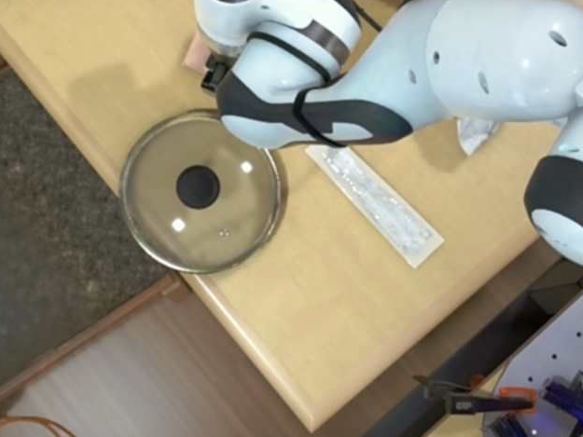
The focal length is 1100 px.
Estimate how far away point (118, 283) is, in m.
1.716
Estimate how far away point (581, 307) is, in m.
1.329
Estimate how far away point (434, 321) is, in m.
1.368
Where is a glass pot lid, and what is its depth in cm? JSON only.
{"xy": [181, 198], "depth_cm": 134.7}
